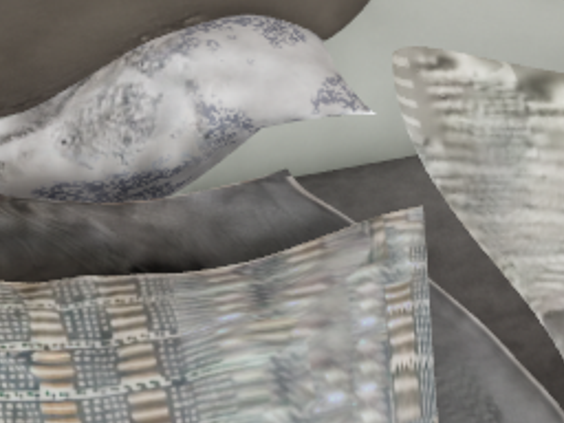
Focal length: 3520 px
Question: Determine whether pixel (393, 124) is located at a distance greater than 5 ft from the camera. Reply YES or NO.
Answer: YES

Question: How far is pixel (417, 18) from pixel (278, 175) (feet)?
Answer: Approximately 1.4 ft

Question: I'd like the distance from the camera to pixel (351, 175). [feet]
Answer: Approximately 10.2 ft

